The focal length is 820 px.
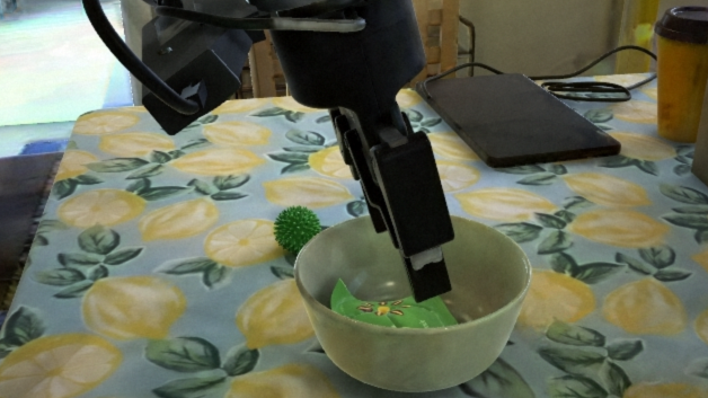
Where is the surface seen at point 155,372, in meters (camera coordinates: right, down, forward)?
(-0.124, 0.108, 0.514)

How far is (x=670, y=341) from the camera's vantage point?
1.716 feet

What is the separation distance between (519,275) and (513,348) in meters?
0.052

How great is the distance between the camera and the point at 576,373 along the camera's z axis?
1.628 feet

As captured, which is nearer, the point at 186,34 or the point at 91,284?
the point at 186,34

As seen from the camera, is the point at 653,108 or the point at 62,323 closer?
the point at 62,323

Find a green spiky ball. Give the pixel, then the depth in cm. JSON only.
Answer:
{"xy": [294, 230], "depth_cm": 63.8}

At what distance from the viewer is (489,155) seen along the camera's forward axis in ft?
2.618

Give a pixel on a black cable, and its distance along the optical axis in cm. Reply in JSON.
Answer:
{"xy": [614, 87], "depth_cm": 96.5}

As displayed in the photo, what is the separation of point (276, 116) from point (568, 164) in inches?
13.25

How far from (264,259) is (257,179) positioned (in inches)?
6.33

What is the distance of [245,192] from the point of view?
0.761 metres

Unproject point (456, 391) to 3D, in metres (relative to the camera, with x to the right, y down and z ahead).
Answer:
(0.062, 0.117, 0.497)

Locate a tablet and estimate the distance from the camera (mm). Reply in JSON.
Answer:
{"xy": [504, 114], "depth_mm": 902}

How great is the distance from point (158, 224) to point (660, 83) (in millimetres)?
526

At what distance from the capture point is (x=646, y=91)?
100.5 cm

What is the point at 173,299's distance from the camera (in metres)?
0.596

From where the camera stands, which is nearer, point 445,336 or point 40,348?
point 445,336

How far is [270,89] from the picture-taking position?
4.392 ft

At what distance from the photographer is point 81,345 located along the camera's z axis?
54.7 centimetres
